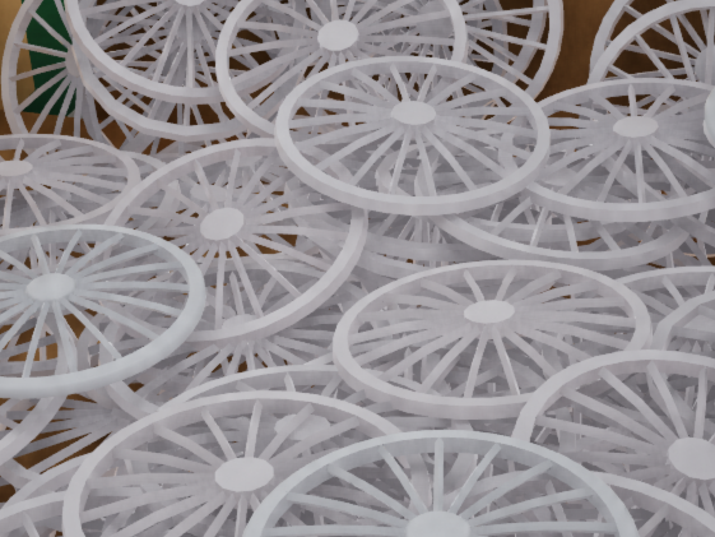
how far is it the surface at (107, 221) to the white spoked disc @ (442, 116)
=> 6.6 cm
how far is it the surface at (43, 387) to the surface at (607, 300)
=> 9.3 cm
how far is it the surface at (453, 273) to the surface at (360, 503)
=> 7.2 cm
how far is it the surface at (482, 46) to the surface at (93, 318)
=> 11.2 cm
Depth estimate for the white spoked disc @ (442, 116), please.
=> 36.2 cm
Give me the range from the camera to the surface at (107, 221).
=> 36.3 cm
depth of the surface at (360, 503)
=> 27.4 cm
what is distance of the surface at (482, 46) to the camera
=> 41.9 cm
